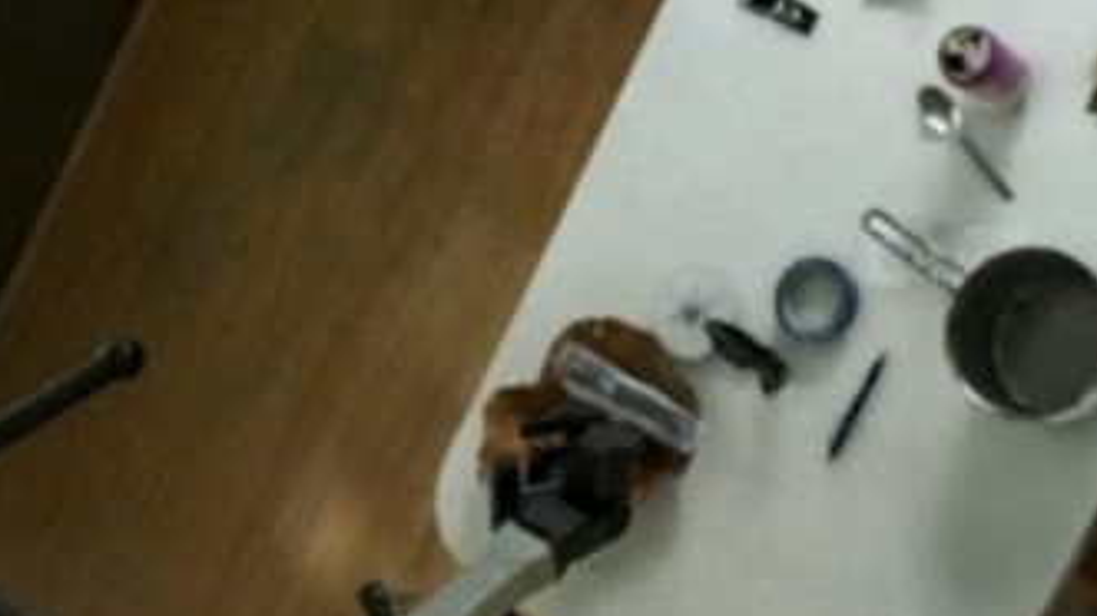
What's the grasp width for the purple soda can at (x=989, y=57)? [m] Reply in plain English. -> The purple soda can at (x=989, y=57) measures 0.07m across.
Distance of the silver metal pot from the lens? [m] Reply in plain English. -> In camera coordinates, the silver metal pot has a depth of 1.78m.
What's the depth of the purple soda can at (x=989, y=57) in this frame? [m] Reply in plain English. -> The picture puts the purple soda can at (x=989, y=57) at a depth of 1.73m.
